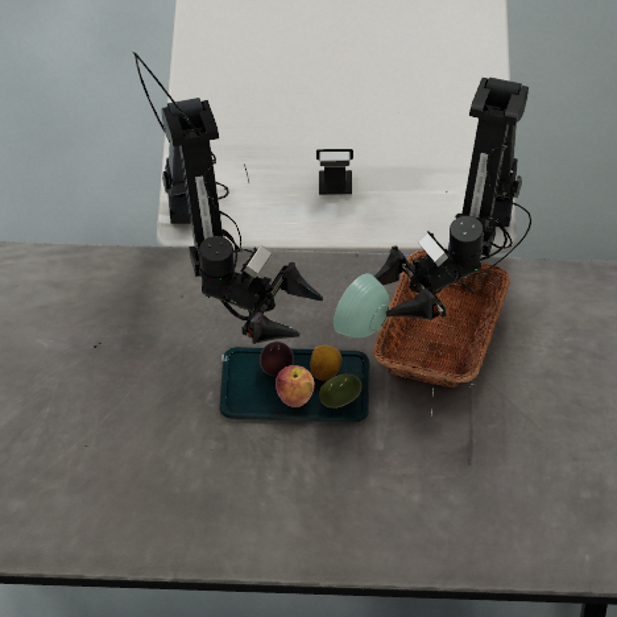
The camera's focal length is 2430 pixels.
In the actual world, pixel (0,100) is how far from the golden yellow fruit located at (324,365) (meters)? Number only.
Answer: 1.89
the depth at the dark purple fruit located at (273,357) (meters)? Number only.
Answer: 4.43
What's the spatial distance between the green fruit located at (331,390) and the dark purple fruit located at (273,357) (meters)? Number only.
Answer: 0.13
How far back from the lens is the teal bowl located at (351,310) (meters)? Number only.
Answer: 4.29
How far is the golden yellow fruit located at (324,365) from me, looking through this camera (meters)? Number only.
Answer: 4.44
